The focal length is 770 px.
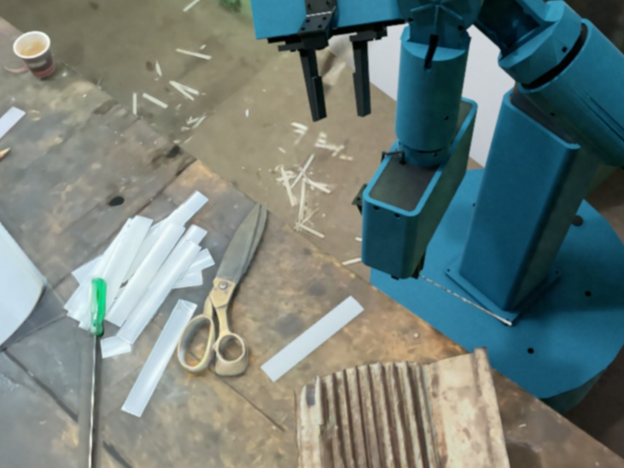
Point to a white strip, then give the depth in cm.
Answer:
[148,266], 92.7 cm

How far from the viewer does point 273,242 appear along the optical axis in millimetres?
948

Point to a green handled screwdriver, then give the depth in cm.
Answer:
[95,286], 90.2 cm

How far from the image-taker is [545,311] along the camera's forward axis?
5.244 ft

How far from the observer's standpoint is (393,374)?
67.6 centimetres

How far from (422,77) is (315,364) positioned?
42.2 cm

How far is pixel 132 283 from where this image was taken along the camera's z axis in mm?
918

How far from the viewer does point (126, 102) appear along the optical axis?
8.247 feet

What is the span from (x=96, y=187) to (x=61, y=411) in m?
0.30

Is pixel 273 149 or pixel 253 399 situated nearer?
pixel 253 399

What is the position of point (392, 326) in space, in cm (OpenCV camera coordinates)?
(9.2, 10.6, 88.4)

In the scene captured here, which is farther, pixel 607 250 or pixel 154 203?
pixel 607 250

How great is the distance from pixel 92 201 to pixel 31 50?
27.7cm

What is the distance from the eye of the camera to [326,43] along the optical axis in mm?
685

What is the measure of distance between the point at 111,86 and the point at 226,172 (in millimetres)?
668

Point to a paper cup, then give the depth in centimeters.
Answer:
[33,43], 110.0 centimeters

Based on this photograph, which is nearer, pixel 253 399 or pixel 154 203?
pixel 253 399

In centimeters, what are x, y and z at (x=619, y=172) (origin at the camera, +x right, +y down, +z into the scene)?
(84.0, -16.7, 211.2)

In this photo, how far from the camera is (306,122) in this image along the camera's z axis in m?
2.25

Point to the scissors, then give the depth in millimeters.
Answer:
(238, 267), 922 millimeters

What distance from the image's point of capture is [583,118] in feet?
1.84
